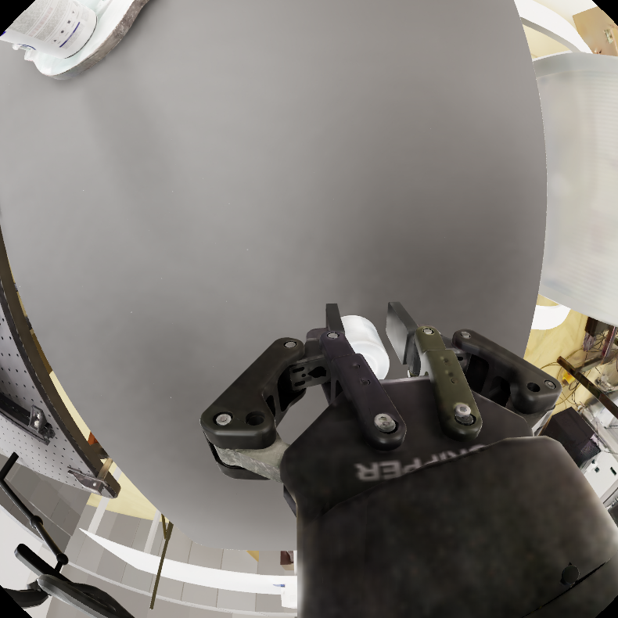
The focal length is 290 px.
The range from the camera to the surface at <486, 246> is 254 millimetres.
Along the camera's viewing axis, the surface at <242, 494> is 417 millimetres out.
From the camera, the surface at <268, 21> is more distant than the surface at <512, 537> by 139 millimetres.
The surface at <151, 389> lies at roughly 317 millimetres from the camera.
